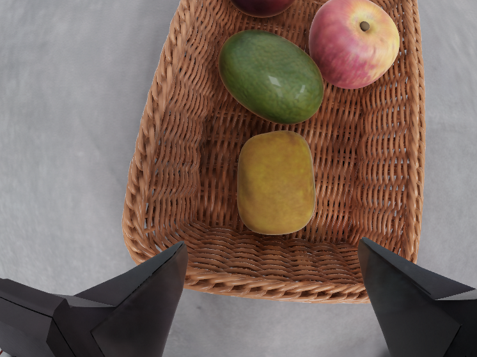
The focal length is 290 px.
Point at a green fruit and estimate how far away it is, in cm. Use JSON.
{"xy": [261, 69], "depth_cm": 18.7}
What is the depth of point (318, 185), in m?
0.230
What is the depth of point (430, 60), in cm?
29.6
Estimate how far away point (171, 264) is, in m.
0.099
